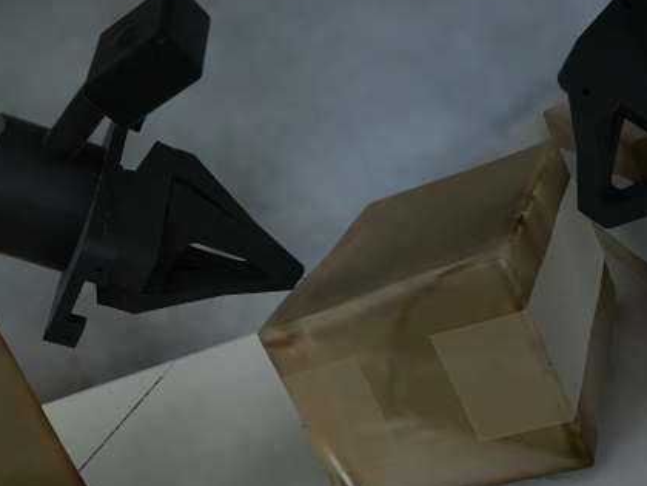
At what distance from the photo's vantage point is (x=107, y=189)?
1.195 ft

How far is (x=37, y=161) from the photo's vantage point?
36.6cm

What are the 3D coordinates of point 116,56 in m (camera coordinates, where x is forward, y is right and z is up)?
(0.327, -0.074, 0.067)

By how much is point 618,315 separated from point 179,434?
258 millimetres

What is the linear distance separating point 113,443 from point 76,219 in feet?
0.794

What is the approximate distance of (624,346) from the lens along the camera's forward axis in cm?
39.1

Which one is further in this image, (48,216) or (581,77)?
(48,216)

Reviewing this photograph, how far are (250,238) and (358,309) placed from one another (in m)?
0.091

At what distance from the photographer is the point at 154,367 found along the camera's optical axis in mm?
686

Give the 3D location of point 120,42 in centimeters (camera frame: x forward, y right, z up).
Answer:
(33.3, -7.4, 7.3)

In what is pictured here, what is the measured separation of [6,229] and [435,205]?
179 millimetres

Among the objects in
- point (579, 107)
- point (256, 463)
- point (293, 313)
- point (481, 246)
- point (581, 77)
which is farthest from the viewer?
point (256, 463)

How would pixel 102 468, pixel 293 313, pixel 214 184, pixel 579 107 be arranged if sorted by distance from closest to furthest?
pixel 579 107 < pixel 293 313 < pixel 214 184 < pixel 102 468

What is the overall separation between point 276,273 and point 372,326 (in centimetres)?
10.1

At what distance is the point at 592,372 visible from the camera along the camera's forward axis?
35.2 cm

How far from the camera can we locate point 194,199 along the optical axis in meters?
0.384

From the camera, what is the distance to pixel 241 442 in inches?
18.94

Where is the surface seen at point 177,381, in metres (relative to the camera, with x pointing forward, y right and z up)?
(0.628, -0.099, -0.094)

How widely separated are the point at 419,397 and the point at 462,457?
0.090 feet

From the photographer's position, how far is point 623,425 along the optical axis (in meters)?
0.336

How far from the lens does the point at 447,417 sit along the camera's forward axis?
1.081 feet

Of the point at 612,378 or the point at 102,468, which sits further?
the point at 102,468

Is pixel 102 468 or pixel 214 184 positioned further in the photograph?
pixel 102 468
